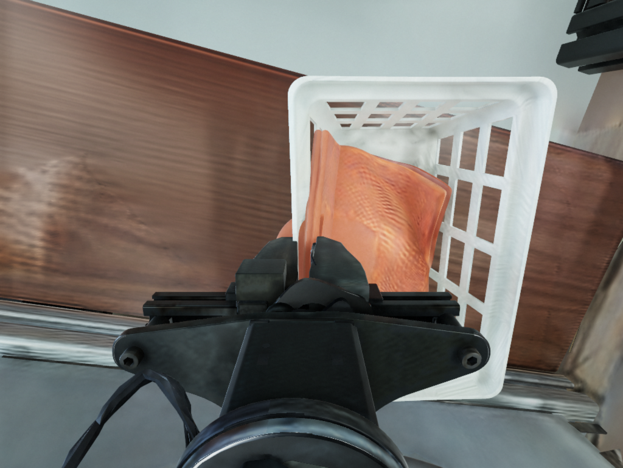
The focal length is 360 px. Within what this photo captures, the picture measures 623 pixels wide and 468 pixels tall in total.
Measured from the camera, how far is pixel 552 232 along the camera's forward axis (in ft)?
0.854

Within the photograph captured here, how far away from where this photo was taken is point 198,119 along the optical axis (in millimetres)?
208

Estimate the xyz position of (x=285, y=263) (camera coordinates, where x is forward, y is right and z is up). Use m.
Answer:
(0.115, -0.009, -0.009)

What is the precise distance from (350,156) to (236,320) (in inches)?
4.73

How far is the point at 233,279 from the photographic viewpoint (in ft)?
0.784

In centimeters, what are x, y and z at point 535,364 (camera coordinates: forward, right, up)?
(29.4, 18.4, -10.6)

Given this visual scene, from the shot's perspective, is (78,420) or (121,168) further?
(121,168)

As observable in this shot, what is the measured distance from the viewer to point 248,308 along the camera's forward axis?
10.6 cm

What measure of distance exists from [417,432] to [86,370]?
7.48 inches

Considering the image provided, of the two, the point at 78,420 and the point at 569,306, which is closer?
the point at 78,420

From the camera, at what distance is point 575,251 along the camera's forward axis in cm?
26.8

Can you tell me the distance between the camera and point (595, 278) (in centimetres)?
27.7

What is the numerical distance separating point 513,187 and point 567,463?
17.9cm

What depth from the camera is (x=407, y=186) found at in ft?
0.646

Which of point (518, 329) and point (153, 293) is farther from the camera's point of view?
point (518, 329)

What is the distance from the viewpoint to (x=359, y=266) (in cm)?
11.8

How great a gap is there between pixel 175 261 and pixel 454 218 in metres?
0.189
